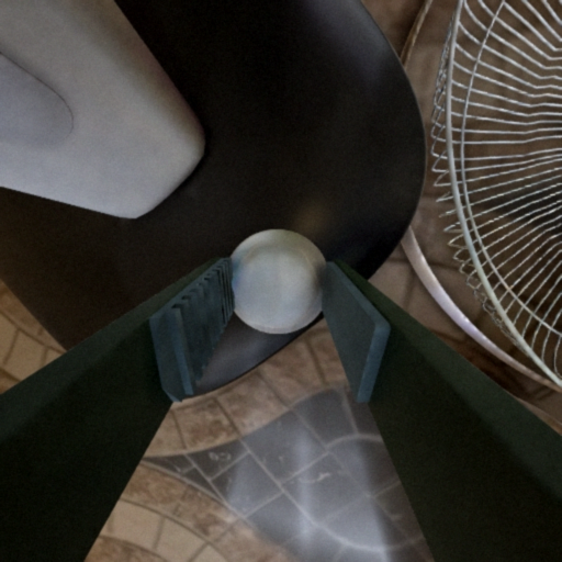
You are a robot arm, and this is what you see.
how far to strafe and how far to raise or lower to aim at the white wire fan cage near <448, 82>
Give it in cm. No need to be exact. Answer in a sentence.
The in-plane displacement between the gripper axis and the white wire fan cage near <448, 82> amounts to 9 centimetres to the right and 9 centimetres up.
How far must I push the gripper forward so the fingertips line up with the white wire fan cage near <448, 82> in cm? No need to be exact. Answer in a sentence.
The gripper's remaining advance to be level with the white wire fan cage near <448, 82> is 5 centimetres.
